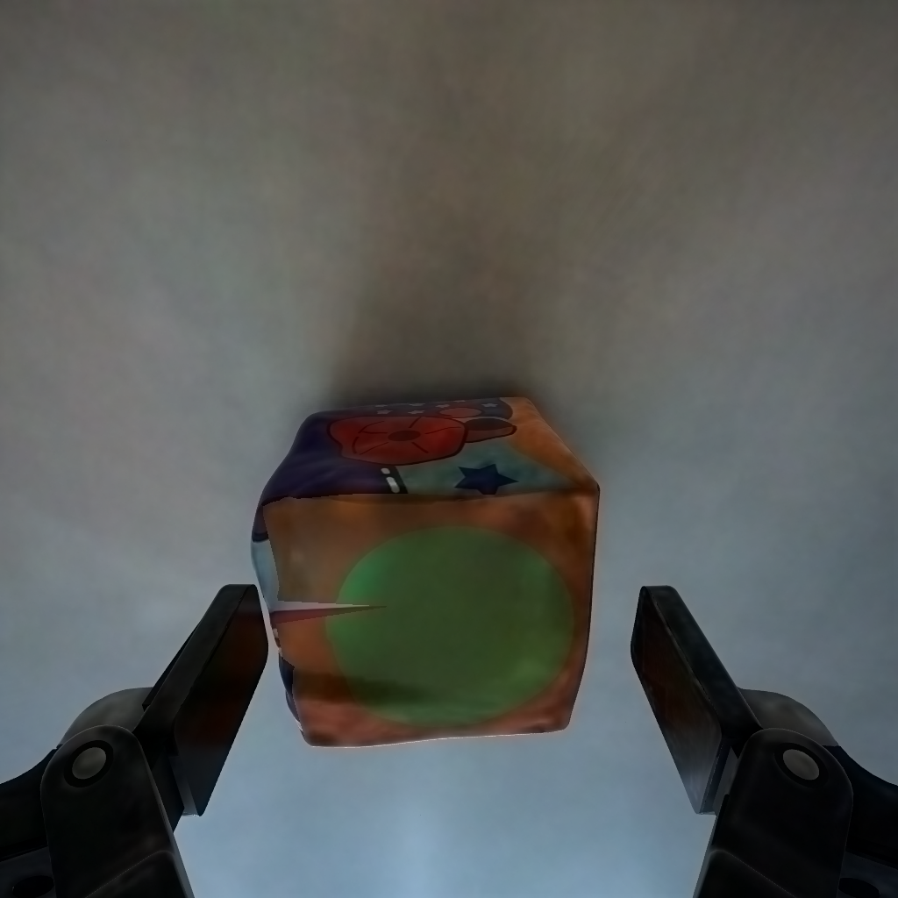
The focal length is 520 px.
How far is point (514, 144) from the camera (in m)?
0.157
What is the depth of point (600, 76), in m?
0.151
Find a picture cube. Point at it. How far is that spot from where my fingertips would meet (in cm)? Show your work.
Where the fingertips would meet: pixel (446, 580), depth: about 13.1 cm
Picture cube: pixel (392, 640), depth: about 12.7 cm
Forward = object depth - fingertip depth = 12.7 - 13.1 = -0.4 cm
Right of the fingertips: about -1.3 cm
Down from the fingertips: about 1.4 cm
Total distance = sqrt(forward^2 + right^2 + down^2) = sqrt((-0.4)^2 + (-1.3)^2 + 1.4^2) = 2.0 cm
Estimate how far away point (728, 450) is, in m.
0.196
